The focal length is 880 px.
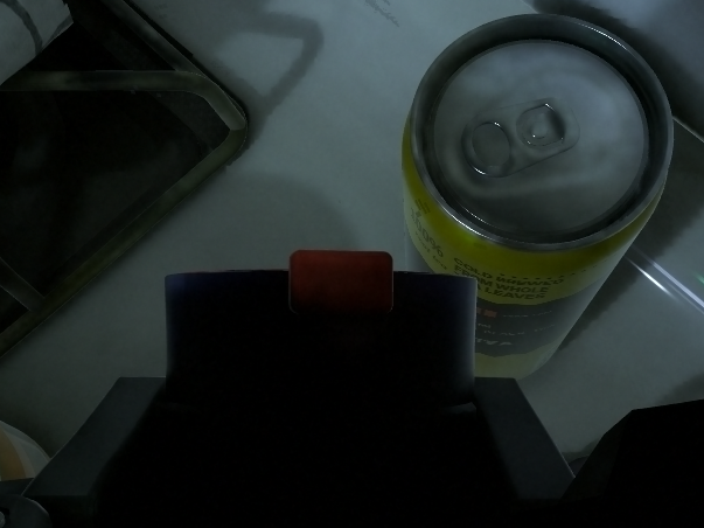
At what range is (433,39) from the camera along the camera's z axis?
33.0 centimetres

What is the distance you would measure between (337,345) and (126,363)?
0.243m

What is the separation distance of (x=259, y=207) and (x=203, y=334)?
0.246 metres

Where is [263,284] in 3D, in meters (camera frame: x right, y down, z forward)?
(-0.009, 0.002, 0.093)

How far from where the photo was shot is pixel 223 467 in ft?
0.302

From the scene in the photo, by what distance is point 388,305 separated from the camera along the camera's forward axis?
0.092 metres

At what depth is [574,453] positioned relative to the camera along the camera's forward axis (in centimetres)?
30.2

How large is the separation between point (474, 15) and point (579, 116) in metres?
0.133

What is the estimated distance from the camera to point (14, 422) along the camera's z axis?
313 mm

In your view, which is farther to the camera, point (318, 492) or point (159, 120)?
point (159, 120)

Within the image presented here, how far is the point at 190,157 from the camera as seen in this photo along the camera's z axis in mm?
366

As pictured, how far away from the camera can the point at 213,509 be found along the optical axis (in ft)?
0.304

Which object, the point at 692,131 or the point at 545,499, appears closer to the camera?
the point at 545,499

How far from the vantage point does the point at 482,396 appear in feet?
0.345

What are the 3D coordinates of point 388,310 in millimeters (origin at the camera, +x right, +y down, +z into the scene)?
(4, 5, 92)

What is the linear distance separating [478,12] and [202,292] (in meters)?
0.232

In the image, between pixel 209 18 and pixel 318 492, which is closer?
pixel 318 492
